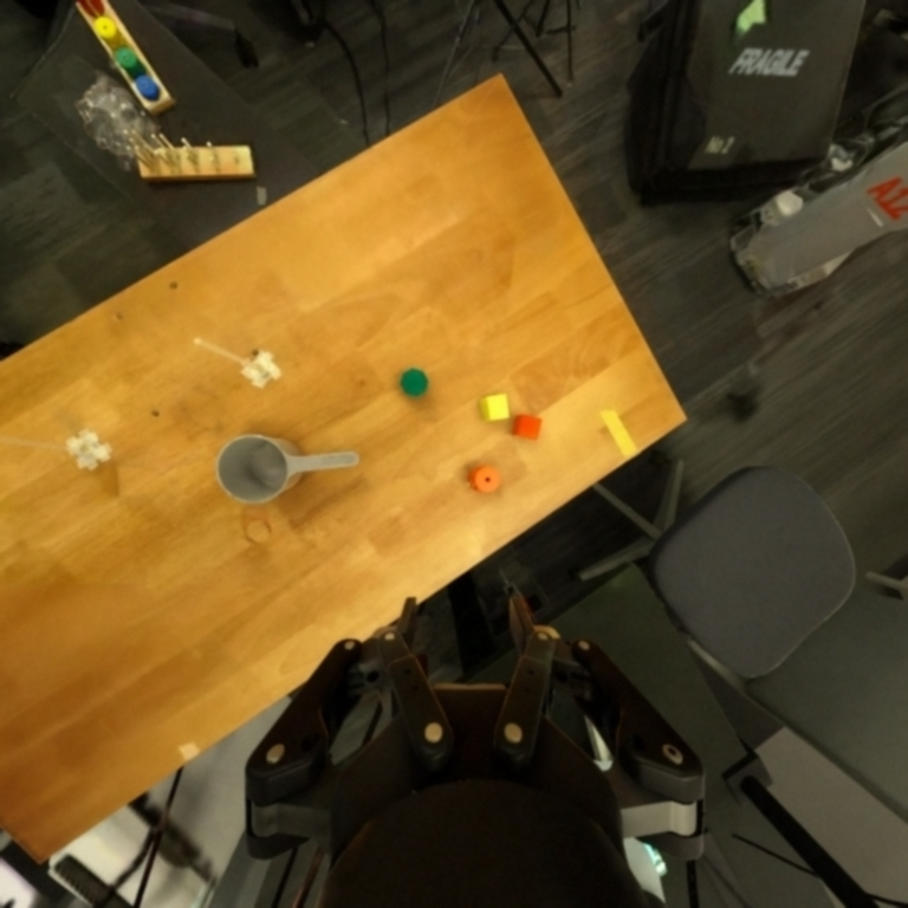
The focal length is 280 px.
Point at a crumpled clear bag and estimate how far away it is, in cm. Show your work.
Position in the image: (111, 112)
Endpoints: (96, 139), (139, 104)
Span in pixels = √((139 - 96)² + (139 - 104)²) = 55 px
True span ≈ 10.8 cm
Depth = focal length · true span / span in pixels = 280 · 10.8 / 55 = 55.0 cm
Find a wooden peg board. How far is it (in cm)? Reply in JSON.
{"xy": [244, 163], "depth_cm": 58.0}
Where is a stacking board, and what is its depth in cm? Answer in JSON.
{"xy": [164, 97], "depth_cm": 55.9}
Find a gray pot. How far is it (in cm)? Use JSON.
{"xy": [267, 464], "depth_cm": 40.4}
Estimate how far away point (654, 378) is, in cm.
45.9
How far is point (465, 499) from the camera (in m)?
0.44
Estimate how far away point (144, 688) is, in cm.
40.9
